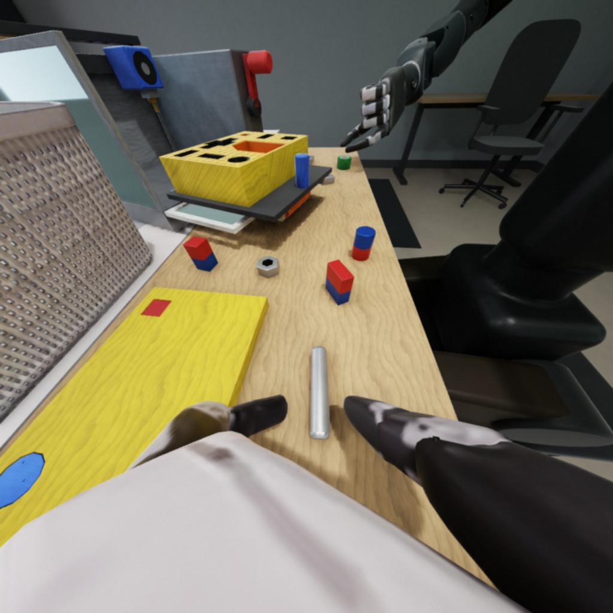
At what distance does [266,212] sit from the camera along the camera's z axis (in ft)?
0.643

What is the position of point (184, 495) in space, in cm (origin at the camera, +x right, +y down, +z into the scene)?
(-1.1, 1.8, 1.7)

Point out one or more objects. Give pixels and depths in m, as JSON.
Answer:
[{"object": "red-blue square block", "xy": [199, 245], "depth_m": 0.186}, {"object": "metal rod", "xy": [321, 422], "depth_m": 0.106}, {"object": "hex nut", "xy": [269, 269], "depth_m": 0.191}, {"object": "red-blue rectangular block", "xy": [339, 279], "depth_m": 0.153}, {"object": "blue disc", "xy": [33, 466], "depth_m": 0.096}, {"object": "blue-red cylinder", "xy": [361, 239], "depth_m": 0.194}]

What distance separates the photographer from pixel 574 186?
0.702 feet

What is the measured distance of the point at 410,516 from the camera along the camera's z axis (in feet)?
0.297

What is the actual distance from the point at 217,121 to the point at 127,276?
317 millimetres

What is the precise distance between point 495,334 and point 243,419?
0.414 metres

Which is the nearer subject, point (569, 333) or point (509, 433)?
point (569, 333)

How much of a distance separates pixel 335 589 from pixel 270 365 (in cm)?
13.4

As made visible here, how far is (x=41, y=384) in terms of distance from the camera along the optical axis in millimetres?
135

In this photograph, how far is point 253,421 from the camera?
0.231ft

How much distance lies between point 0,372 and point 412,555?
0.224m

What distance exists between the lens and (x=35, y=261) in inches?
4.90

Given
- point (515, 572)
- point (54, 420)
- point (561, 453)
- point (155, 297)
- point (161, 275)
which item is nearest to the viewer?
point (515, 572)

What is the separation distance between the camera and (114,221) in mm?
172

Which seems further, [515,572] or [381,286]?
[381,286]

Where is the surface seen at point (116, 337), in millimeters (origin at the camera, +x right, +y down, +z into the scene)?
(-146, 24, 143)

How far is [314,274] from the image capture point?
0.202 meters
